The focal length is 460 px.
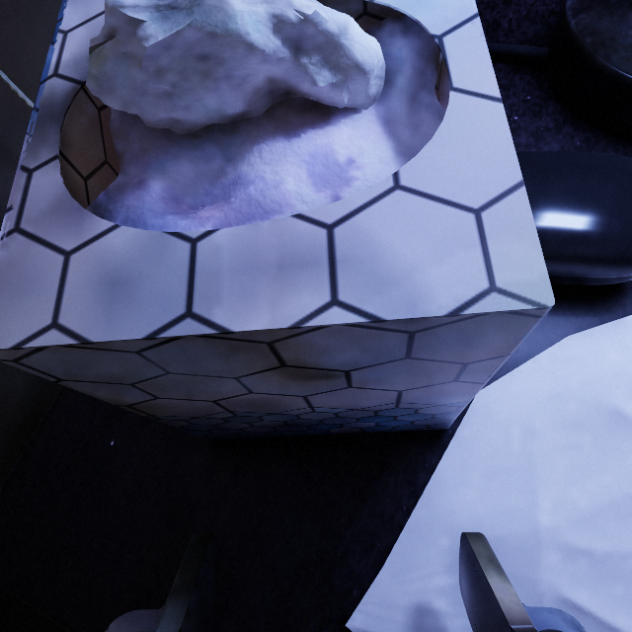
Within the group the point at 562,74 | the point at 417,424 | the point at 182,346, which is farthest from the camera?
the point at 562,74

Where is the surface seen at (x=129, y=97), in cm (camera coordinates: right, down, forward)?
(-4.3, -5.1, 10.8)

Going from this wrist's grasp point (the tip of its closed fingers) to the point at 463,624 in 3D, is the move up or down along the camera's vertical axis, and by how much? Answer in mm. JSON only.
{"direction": "down", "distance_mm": 31}

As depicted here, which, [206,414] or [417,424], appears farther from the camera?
[417,424]

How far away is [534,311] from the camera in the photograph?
78 mm

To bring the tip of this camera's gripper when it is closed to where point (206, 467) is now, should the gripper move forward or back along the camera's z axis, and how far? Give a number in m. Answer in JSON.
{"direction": "forward", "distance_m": 0.049}

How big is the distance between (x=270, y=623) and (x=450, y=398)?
116 mm

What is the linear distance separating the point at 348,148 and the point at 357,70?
17mm

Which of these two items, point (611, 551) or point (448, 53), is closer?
point (448, 53)

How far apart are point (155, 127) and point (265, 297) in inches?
2.70

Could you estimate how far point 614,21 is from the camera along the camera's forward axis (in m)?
0.224

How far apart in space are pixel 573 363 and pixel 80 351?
0.182m

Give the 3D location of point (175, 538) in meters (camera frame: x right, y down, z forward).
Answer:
(-0.059, 0.093, 0.195)

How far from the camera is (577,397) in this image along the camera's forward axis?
18.3cm

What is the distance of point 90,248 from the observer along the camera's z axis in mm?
95

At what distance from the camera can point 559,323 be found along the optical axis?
204 mm

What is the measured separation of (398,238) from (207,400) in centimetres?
7.7

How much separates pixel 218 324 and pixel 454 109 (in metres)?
0.064

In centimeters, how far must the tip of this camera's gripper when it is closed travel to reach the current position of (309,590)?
4.1

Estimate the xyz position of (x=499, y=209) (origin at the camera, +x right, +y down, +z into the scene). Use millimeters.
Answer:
(33, -19, 84)

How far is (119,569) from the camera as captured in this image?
0.193 m

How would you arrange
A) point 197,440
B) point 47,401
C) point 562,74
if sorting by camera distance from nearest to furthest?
point 197,440 < point 562,74 < point 47,401

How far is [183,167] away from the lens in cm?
11.6

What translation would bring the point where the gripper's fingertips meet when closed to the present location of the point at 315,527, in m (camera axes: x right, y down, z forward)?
(-0.007, 0.011, 0.033)

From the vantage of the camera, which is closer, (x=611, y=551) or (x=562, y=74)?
(x=611, y=551)

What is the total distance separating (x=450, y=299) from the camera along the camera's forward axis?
0.079m

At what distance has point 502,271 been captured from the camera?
8.0 centimetres
